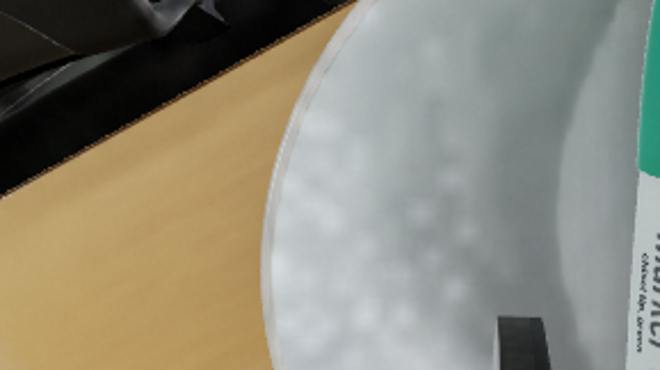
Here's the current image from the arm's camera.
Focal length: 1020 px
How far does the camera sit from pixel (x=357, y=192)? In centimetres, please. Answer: about 24.0 centimetres
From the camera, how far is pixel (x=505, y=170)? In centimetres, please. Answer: about 26.0 centimetres
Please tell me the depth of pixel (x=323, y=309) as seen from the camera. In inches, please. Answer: about 9.1 inches
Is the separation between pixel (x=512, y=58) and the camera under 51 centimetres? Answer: yes
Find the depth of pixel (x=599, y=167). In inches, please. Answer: about 10.1 inches
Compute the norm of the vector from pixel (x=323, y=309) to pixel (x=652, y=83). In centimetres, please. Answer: about 9.0 centimetres
